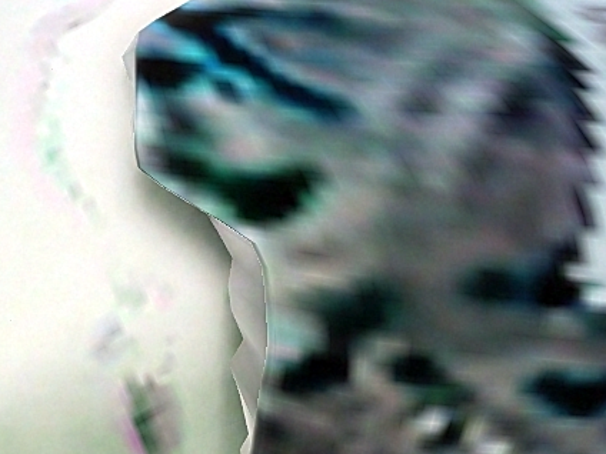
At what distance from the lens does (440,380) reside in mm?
106

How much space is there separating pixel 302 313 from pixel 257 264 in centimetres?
1.5

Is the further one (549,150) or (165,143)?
(165,143)

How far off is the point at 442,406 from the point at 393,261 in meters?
0.022

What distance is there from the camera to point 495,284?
103 millimetres

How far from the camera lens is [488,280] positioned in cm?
10.3

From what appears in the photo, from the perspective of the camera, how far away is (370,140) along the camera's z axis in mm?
119

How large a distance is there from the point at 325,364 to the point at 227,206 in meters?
0.033

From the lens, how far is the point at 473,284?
10.4 centimetres

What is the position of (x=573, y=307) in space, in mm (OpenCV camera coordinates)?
(37, 11, 99)

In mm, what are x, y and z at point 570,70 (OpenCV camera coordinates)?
(40, -24, 110)

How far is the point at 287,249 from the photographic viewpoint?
11.9 centimetres

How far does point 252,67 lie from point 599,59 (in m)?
0.060

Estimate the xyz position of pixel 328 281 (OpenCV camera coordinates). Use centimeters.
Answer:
(0.4, 0.8, 11.3)

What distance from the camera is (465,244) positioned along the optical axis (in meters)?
0.105

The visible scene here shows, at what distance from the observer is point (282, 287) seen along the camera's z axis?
4.64 inches

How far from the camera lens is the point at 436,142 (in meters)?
0.113

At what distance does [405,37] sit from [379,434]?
0.066m

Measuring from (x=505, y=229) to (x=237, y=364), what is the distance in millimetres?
59

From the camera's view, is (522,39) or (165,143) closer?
(522,39)
